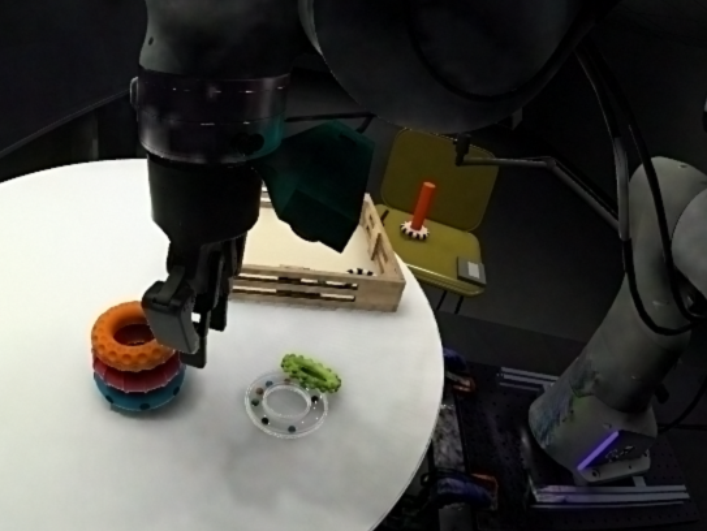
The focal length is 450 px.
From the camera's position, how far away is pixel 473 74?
0.14m

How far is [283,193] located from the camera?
21.7 cm

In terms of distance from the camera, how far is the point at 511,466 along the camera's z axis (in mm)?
544

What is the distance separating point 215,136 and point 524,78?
15.0 centimetres

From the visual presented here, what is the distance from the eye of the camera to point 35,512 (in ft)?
0.86

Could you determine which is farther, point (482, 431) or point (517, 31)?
point (482, 431)

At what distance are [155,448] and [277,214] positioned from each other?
278mm

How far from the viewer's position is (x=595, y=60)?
0.581 feet

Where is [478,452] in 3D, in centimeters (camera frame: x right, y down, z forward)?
(17.5, 25.1, 55.5)

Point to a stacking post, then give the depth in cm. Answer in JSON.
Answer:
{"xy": [425, 197], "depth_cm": 147.6}

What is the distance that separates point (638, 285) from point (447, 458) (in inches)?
12.92

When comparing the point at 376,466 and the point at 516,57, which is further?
the point at 376,466

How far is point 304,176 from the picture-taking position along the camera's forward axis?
0.22 meters

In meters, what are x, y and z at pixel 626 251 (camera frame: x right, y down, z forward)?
(0.150, -0.009, 0.213)

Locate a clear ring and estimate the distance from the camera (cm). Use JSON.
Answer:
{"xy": [287, 423], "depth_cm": 39.5}

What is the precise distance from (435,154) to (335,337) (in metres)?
1.24

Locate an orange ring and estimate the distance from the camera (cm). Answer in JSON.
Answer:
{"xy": [104, 333], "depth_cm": 35.8}

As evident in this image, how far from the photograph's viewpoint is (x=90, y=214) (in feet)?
2.18

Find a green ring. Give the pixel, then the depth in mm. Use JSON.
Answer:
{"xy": [287, 361], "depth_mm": 450}

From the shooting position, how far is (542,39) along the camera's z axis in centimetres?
14.0

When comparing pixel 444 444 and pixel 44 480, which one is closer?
pixel 44 480
